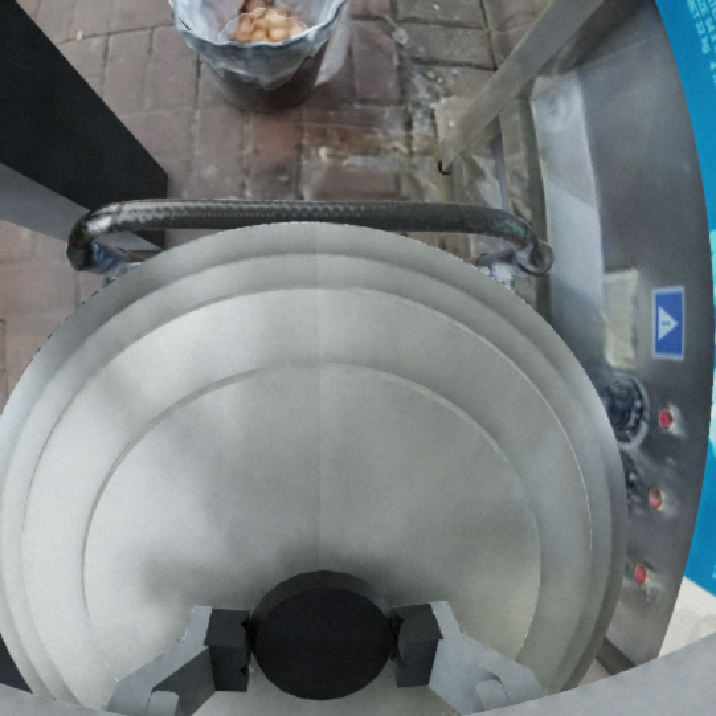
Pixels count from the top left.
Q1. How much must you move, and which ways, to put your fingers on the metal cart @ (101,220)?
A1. The fingertips will meet the metal cart after a gripper-frame move of 12.5 cm left, 12.3 cm up and 17.4 cm forward.

